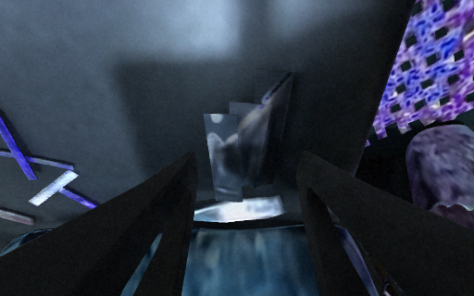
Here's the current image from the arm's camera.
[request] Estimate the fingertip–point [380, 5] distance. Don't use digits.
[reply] seven centimetres
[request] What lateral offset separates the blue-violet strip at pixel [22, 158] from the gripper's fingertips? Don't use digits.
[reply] left ten centimetres
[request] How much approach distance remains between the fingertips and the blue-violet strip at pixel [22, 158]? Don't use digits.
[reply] one centimetre
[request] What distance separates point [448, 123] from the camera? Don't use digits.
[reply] thirty-four centimetres
